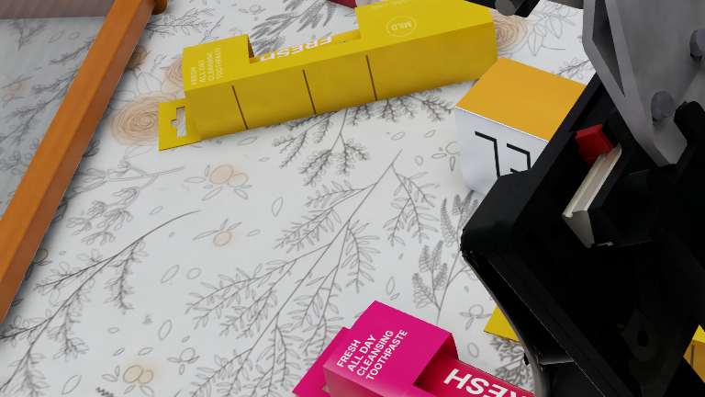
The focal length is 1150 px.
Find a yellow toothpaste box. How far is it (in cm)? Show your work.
Position in the image: (381, 62)
Edge pixels: (185, 95), (493, 25)
Span in the image = sqrt((493 - 185)**2 + (95 - 25)**2) = 316 px
True span ~ 15.2 cm
Depth = focal length * true span / span in the image = 1150 * 15.2 / 316 = 55.3 cm
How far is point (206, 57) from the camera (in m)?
0.566
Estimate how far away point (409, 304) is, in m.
0.482
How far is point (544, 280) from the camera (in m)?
0.219
